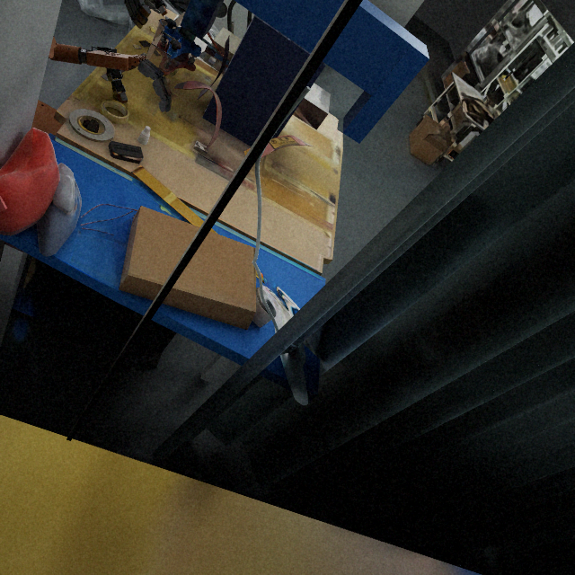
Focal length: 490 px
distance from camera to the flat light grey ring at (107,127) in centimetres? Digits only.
155
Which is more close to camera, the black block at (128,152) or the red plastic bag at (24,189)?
red plastic bag
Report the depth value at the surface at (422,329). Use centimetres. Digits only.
133
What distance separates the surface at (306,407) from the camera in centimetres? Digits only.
171
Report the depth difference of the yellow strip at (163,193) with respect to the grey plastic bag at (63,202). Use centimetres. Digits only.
32
